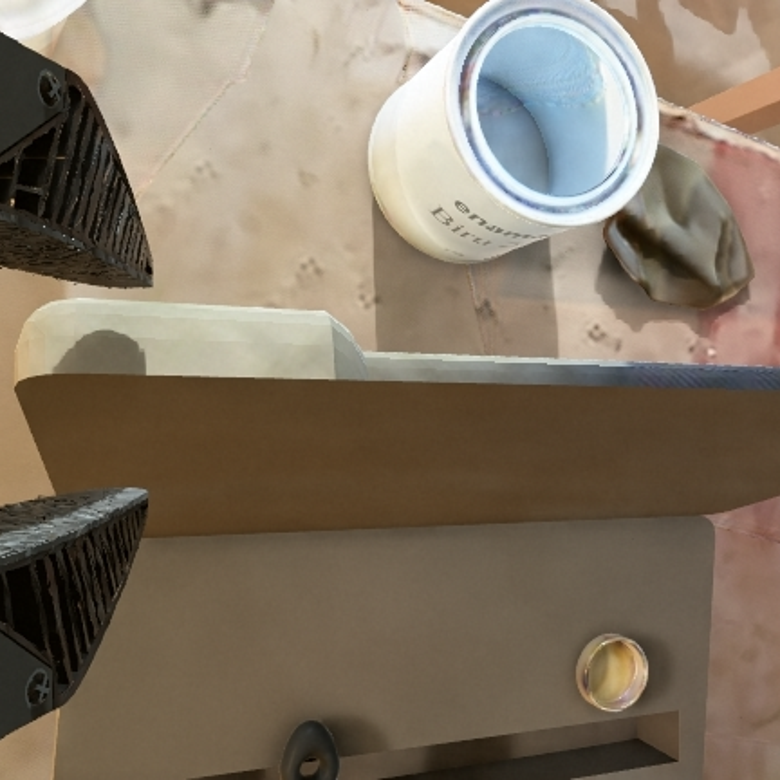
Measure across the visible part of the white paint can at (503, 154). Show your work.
Real size ≈ 15.8 cm
Edges: (411, 245), (628, 33)
Size in pixels = sqrt((628 - 411)^2 + (245 - 33)^2) = 303 px
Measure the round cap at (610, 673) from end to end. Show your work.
Real size ≈ 3.8 cm
Edges: (595, 705), (628, 639)
Size in pixels = sqrt((628 - 595)^2 + (705 - 639)^2) = 74 px
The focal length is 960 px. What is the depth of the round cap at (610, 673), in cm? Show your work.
Depth = focal length * real size / size in pixels = 960 * 3.8 / 74 = 49.3 cm
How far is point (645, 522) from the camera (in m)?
0.519
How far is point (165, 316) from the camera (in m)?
0.205
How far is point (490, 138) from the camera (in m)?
0.544
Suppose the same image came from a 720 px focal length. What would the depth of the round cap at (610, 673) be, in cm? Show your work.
Depth = focal length * real size / size in pixels = 720 * 3.8 / 74 = 37.0 cm
